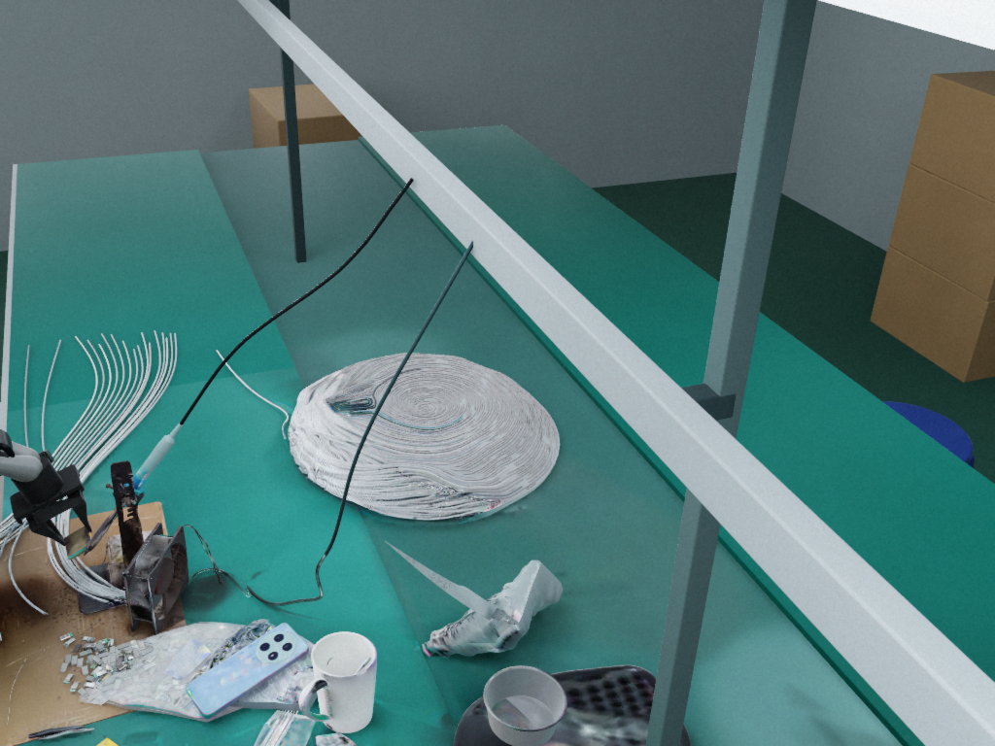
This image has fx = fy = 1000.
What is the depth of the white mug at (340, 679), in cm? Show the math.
Physical size ≈ 12.9 cm
Opposite edges: (331, 729), (350, 632)
Size in the image = √((350 − 331)² + (729 − 632)²) = 99 px
Depth = focal length × physical size / size in the image = 1000 × 12.9 / 99 = 130.3 cm
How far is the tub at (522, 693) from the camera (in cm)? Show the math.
Physical size ≈ 10.5 cm
Opposite edges: (485, 705), (567, 705)
Size in the image = 567 − 485 = 82 px
Depth = focal length × physical size / size in the image = 1000 × 10.5 / 82 = 128.0 cm
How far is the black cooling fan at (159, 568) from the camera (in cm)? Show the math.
Physical size ≈ 15.1 cm
Opposite edges: (130, 621), (183, 528)
Size in the image = √((183 − 130)² + (621 − 528)²) = 107 px
Depth = focal length × physical size / size in the image = 1000 × 15.1 / 107 = 141.1 cm
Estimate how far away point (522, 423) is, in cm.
191.7
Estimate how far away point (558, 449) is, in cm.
194.9
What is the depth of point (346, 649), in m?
1.351
